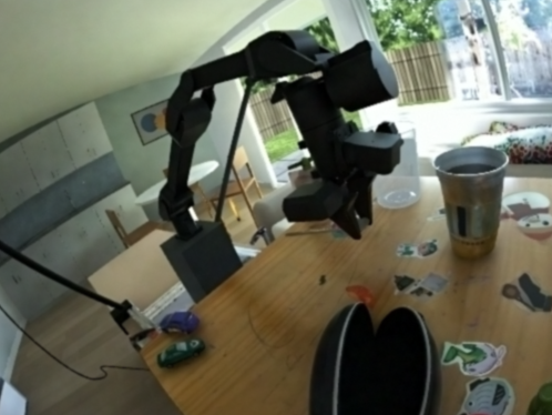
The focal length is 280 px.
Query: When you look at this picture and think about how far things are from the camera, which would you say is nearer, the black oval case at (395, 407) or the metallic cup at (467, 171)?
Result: black oval case
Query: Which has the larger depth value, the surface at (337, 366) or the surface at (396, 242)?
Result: surface at (396, 242)
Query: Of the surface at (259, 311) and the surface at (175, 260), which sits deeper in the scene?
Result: surface at (175, 260)
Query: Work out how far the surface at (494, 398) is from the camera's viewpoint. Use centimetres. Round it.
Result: 14
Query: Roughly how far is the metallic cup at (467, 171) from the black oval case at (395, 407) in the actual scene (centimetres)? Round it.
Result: 30
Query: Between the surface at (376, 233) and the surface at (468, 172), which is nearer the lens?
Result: surface at (468, 172)
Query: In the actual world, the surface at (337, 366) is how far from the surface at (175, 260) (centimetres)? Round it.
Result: 62
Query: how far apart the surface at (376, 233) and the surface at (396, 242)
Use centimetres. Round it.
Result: 5
